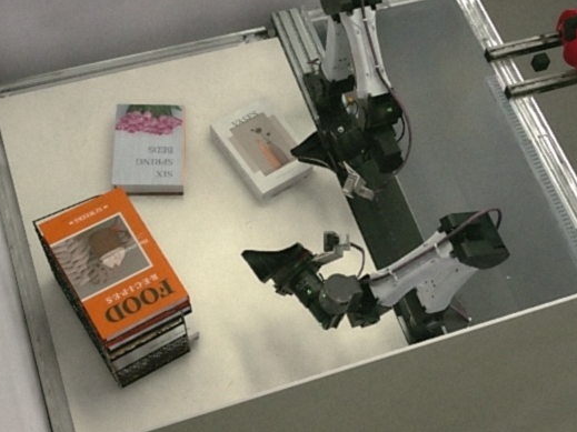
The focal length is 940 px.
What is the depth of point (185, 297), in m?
1.76
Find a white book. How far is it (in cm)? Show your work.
Pixel: (266, 149)
Endpoints: (235, 111), (292, 186)
Span in the image = sqrt((292 - 235)^2 + (186 - 111)^2) = 94 px
Real span: about 22.5 cm
Depth = focal length * real span / span in the image = 940 * 22.5 / 94 = 225.0 cm
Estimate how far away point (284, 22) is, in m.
2.40
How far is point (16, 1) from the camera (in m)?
2.08
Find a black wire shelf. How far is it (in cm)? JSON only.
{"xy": [145, 372], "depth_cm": 190.9}
